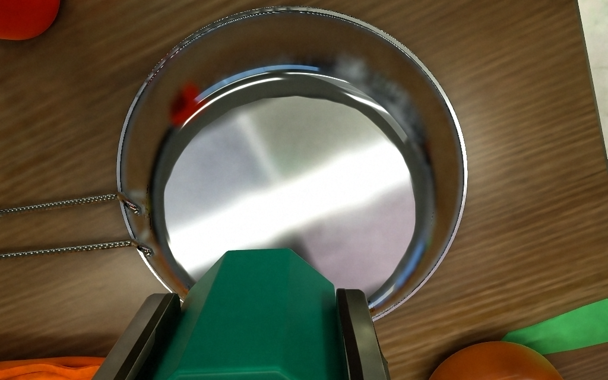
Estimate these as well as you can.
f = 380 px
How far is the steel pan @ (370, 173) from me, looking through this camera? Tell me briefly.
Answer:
That's 12.2 cm.
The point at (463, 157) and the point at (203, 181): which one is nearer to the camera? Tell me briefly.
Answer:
That's the point at (203, 181).
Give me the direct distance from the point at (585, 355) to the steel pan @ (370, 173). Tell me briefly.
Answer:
Roughly 14.5 cm in a straight line.
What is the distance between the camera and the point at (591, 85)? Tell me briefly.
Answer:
I'd estimate 13.7 cm.
